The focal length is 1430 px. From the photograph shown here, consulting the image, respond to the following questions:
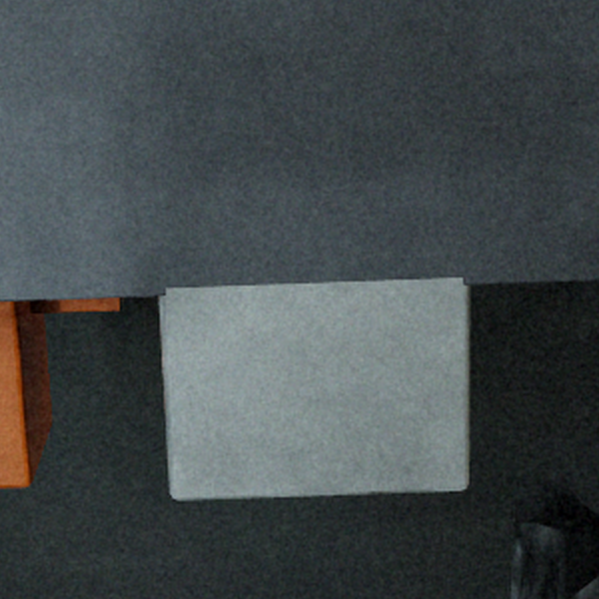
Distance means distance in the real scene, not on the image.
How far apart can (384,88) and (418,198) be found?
13mm

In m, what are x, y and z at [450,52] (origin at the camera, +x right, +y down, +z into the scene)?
(0.017, -0.027, 0.157)

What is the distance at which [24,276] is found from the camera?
162 mm

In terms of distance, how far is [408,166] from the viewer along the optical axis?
0.161 metres

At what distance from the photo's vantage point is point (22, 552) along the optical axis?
246 millimetres

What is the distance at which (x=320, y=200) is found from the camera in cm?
16.1

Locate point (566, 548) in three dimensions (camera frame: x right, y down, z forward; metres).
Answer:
(0.022, 0.021, 0.121)

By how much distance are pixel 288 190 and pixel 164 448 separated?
9.1 centimetres

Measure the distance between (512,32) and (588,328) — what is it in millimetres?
91

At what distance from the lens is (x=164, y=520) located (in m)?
0.245

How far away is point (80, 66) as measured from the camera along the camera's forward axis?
0.511ft

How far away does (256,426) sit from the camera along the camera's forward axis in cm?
16.9

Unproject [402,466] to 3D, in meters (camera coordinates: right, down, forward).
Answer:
(0.012, 0.020, 0.171)

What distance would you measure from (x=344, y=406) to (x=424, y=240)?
0.072 ft

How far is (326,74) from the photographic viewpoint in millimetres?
157

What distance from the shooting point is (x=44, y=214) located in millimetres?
160
